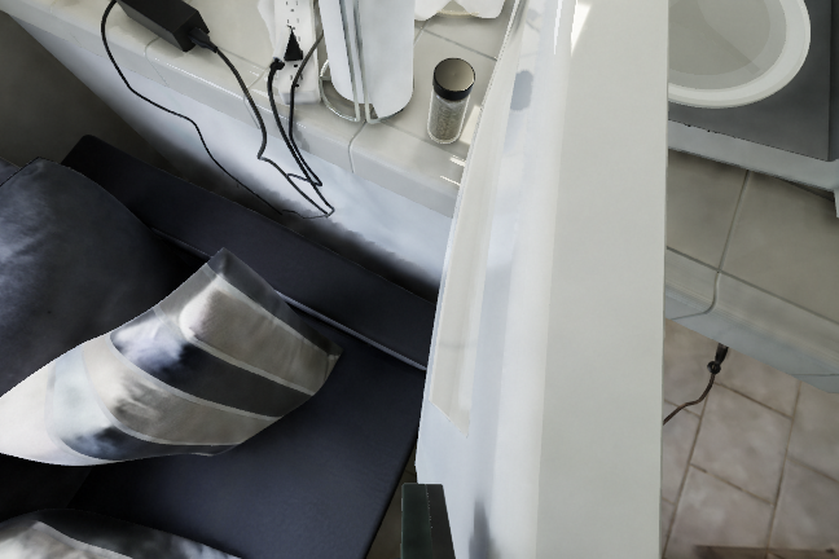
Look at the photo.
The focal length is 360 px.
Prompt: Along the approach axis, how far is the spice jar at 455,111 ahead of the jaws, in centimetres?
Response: 29.5 centimetres ahead.

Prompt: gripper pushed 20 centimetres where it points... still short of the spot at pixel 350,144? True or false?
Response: True

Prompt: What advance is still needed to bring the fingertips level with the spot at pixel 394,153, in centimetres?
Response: 34.1 centimetres or so.

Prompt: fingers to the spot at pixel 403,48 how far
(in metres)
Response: Close to 0.422 metres.

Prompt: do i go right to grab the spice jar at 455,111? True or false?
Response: True

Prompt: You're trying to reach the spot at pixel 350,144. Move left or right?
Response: That's left.

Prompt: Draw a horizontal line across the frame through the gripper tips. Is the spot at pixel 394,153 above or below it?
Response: In the frame, the spot at pixel 394,153 is above the gripper tips.

